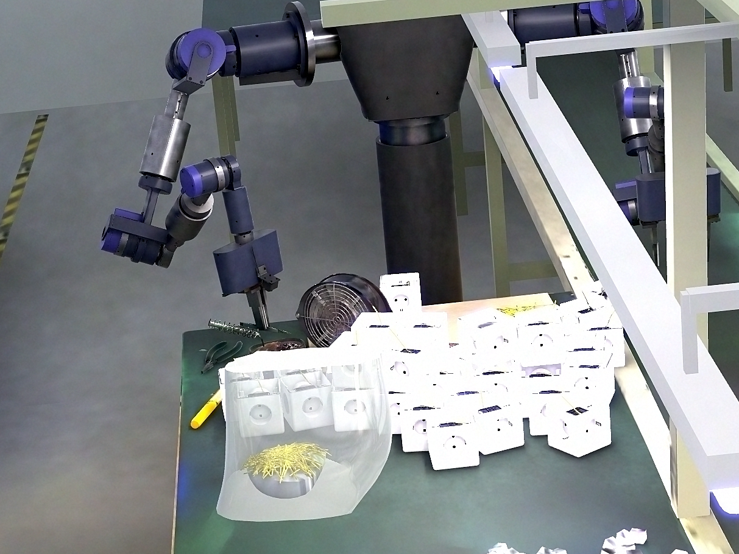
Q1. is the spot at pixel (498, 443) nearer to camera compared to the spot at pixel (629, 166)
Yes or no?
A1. Yes.

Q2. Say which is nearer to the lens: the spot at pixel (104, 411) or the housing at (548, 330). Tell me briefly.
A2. That would be the housing at (548, 330).

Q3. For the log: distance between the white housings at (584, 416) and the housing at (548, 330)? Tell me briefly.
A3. I get 23 centimeters.

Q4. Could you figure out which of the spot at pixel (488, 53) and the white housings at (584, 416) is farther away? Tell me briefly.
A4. The white housings at (584, 416) sits farther back.

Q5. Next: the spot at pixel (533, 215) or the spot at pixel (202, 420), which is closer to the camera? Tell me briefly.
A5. Going with the spot at pixel (202, 420).

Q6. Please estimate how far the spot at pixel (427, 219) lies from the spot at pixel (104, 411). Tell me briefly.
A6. It comes to 167 centimeters.

